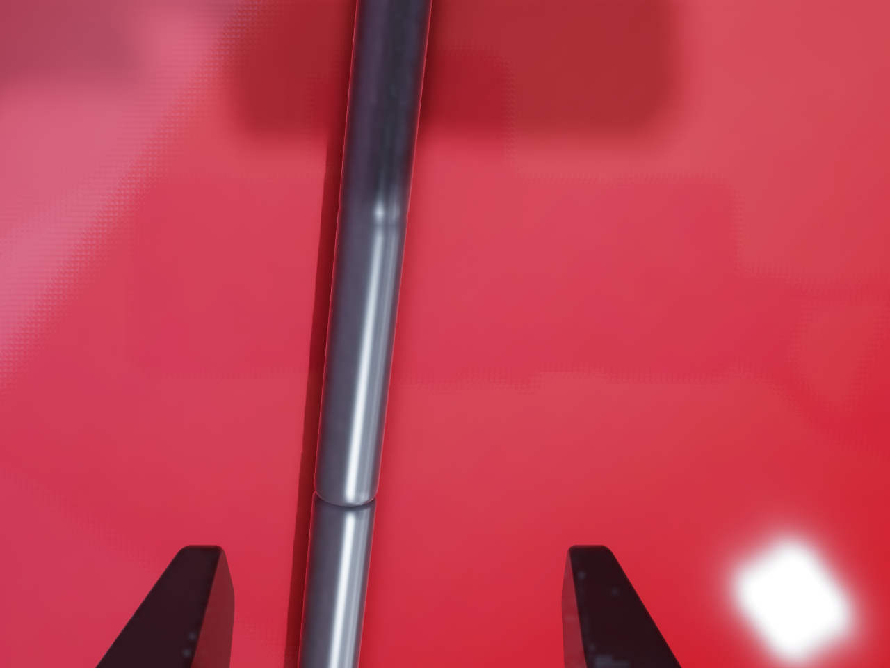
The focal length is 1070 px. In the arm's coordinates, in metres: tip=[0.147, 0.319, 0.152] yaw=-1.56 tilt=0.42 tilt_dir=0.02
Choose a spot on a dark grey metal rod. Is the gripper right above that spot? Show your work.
Dark grey metal rod: at (348, 373)
Where the gripper would land: (418, 337)
Error right in the image ≈ -0.011 m
Error up in the image ≈ -0.002 m
Image right, in the arm's axes = (cos(yaw), sin(yaw)) = (cos(-1.56), sin(-1.56)) = (0.011, -1.000)
Image up, in the arm's axes = (-sin(yaw), cos(yaw)) = (1.000, 0.011)
Move = error right × image right + error up × image up = -0.011 × (0.011, -1.000) + (-0.002) × (1.000, 0.011) = (-0.002, 0.011) m
Target = tip + move = (0.147, 0.319) + (-0.002, 0.011) = (0.145, 0.330) m
Distance to move = √((-0.002)² + 0.011²) = 0.011 m
Lined up (within 0.02 m)? 0.011 < 0.02, so yes
